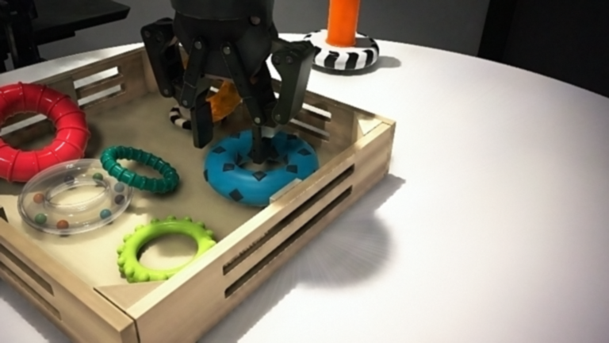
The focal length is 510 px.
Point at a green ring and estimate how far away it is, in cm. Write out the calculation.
Pixel: (169, 171)
Opposite edges: (101, 154), (178, 184)
Size in the image = sqrt((178 - 101)^2 + (184 - 154)^2) = 83 px
Actual size ≈ 6.3 cm
Depth = focal length * actual size / size in the image = 510 * 6.3 / 83 = 38.7 cm
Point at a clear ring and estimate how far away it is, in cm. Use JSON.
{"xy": [86, 174], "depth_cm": 41.2}
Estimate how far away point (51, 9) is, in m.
0.83
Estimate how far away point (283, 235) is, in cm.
34.3
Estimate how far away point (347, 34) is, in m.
0.65
